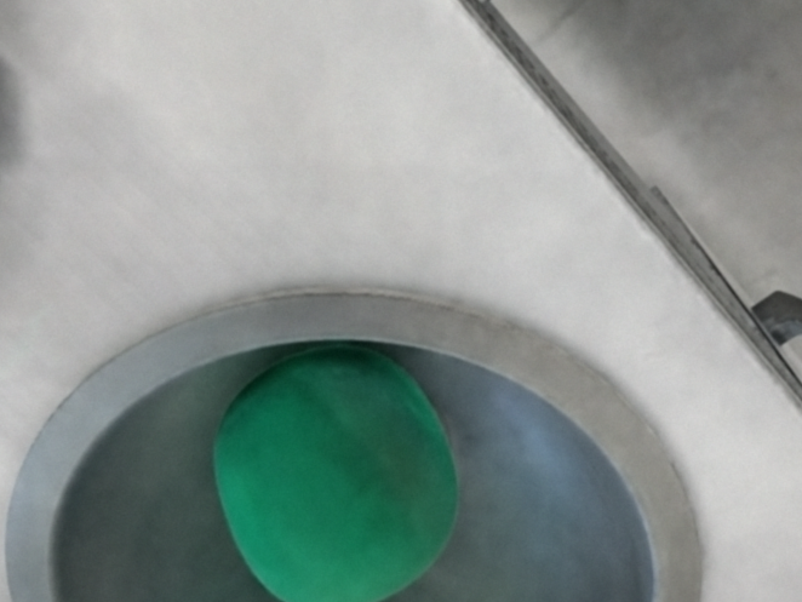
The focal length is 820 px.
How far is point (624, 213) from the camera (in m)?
0.163
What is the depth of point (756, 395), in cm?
17.7
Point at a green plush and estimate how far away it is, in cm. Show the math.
Location: (354, 515)
Edges: (289, 355), (381, 601)
Apparent size = √((381 − 289)² + (601 − 355)²) = 263 px
True size ≈ 6.5 cm
Distance from the camera = focal length × true size ÷ apparent size = 820 × 6.5 ÷ 263 = 20.3 cm
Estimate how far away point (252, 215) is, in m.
0.165
